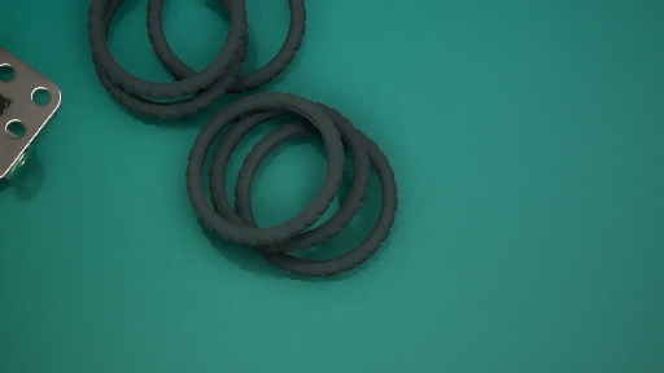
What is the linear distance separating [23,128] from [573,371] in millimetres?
140

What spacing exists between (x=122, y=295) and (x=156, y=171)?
0.030 m

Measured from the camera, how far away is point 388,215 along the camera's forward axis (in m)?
0.493

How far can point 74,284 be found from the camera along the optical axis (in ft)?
1.613

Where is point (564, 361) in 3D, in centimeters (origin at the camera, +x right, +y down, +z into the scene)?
(5.3, 4.0, 48.9)

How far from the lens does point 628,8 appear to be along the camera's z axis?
0.510 meters

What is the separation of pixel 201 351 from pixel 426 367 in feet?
0.169

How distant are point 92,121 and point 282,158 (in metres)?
0.045

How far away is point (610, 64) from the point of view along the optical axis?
506 mm

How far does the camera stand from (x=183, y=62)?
1.657 ft

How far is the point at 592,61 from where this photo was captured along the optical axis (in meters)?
0.506

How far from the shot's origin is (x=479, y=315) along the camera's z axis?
491 millimetres

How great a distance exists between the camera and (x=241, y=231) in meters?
0.484

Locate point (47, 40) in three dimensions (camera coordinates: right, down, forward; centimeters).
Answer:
(-6.7, -3.5, 50.6)
